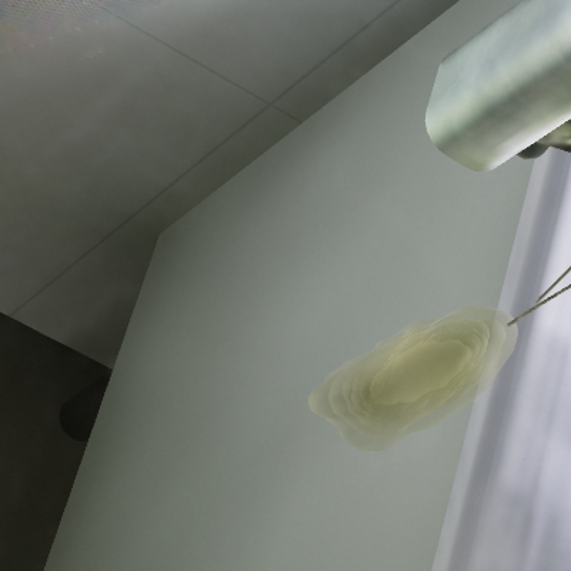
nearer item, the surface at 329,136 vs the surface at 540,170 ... surface at 540,170
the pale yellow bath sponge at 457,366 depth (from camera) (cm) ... 65
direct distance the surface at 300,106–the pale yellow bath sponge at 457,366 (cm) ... 75
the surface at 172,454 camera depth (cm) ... 132
